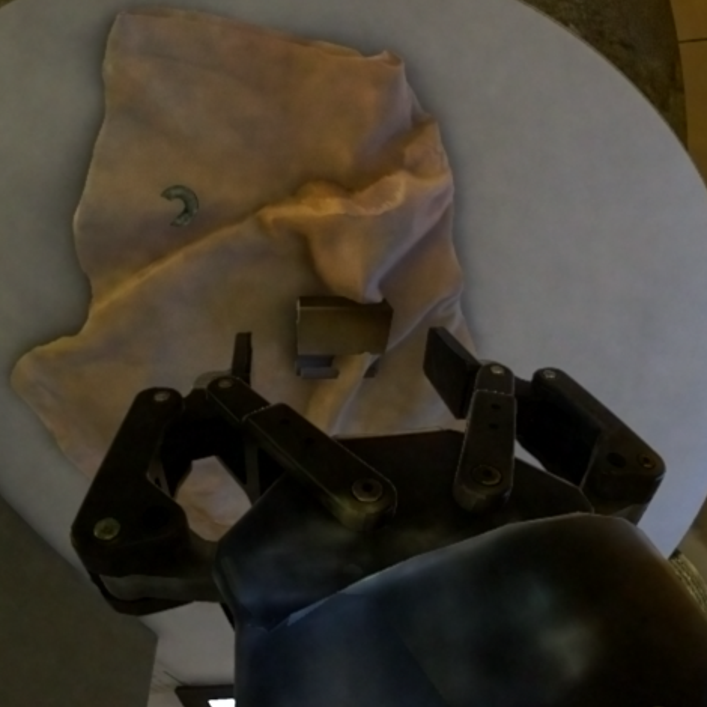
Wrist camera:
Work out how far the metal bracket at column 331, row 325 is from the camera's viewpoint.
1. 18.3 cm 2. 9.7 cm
1. 18.3 cm
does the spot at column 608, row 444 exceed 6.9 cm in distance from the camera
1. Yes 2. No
1. Yes
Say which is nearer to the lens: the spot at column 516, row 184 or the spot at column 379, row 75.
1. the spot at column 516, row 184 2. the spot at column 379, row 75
2. the spot at column 379, row 75
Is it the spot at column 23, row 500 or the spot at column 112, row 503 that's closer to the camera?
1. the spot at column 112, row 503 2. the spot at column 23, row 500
1. the spot at column 112, row 503
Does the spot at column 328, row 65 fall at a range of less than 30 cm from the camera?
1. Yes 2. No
1. Yes
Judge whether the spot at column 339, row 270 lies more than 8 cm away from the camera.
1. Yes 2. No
1. Yes
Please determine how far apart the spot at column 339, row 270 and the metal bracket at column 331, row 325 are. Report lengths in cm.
2.5 cm
